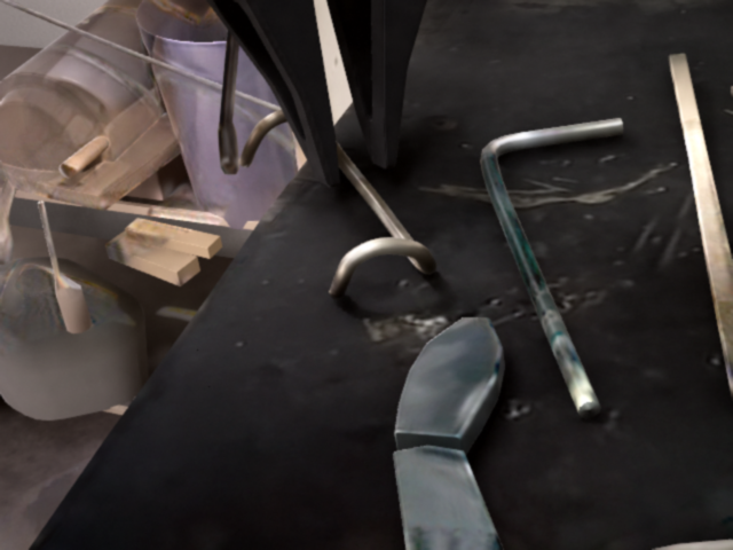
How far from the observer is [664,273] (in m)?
0.283

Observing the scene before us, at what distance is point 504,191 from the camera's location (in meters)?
0.307

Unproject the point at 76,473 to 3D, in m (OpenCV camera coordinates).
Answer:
(-0.506, 0.346, 1.828)

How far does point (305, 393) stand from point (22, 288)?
1.481 meters

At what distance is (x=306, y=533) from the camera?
0.223m

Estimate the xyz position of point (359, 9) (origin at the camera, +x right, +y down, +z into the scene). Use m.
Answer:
(-0.002, -0.083, 0.327)

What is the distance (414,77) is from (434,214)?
93mm

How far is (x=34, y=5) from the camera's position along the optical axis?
6.329 feet

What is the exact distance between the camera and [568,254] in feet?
0.964

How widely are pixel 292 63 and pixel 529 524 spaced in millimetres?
138

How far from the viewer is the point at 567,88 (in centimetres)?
37.3

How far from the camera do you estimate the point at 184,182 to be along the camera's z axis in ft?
5.012

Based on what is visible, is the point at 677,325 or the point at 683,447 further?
the point at 677,325

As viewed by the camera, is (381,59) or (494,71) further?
(494,71)

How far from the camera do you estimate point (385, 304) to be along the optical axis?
28.3 cm

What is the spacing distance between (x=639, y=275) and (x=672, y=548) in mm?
95

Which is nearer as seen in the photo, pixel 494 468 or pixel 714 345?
pixel 494 468
